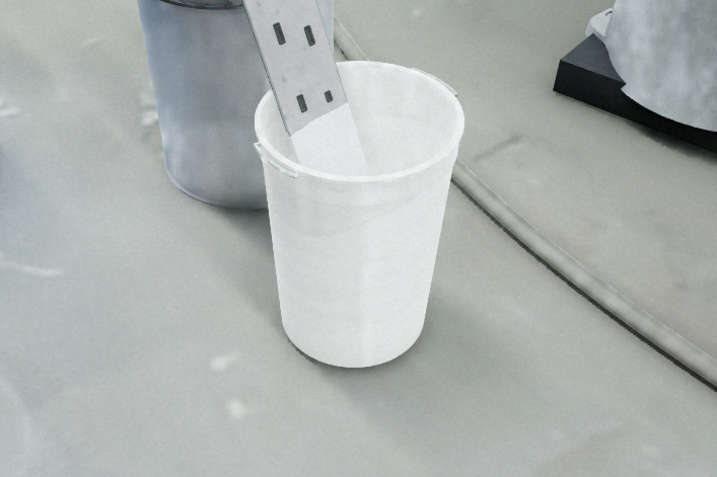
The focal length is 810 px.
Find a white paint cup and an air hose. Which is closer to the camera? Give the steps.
White paint cup: at (357, 309), depth ≈ 36.4 cm
Air hose: at (614, 302), depth ≈ 41.2 cm
Comparison: 36.4 < 41.2
Answer: white paint cup
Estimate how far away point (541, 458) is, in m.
0.363
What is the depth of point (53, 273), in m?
0.456
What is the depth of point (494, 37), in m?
0.610
